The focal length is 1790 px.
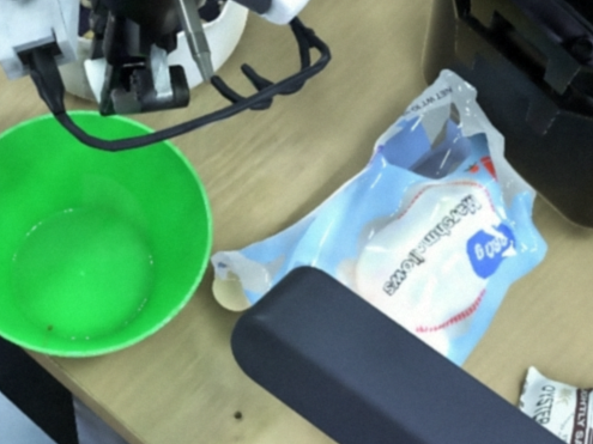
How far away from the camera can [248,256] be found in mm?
1075

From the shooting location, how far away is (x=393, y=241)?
104.6 centimetres

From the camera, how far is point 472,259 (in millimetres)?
1039

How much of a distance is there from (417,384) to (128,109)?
1.396 ft

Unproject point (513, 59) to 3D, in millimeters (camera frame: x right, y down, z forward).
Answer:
(120, -90, 998)

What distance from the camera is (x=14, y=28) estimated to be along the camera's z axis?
82.6 cm

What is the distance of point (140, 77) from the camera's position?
3.043ft

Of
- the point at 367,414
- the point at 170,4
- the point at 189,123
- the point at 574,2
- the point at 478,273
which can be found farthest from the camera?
the point at 574,2

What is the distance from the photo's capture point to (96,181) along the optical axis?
1.11m

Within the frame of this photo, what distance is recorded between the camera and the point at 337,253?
1050mm

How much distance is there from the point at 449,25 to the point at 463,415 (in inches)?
21.59

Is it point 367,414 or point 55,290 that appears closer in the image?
point 367,414

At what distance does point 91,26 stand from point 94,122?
0.09 metres

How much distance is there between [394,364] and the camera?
56.1 centimetres

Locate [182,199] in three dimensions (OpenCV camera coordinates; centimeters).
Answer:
(-6.9, -1.4, 107.8)

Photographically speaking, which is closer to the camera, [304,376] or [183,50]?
[304,376]

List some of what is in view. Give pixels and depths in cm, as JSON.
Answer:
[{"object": "green bowl", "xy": [90, 277], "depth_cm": 109.7}]
